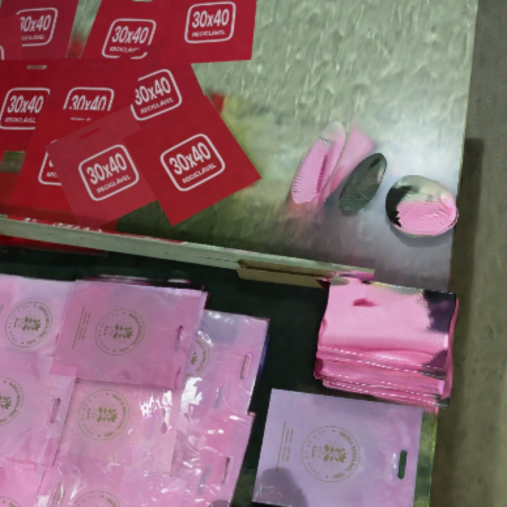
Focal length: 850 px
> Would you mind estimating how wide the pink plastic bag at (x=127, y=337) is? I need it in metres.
Close to 0.41m.
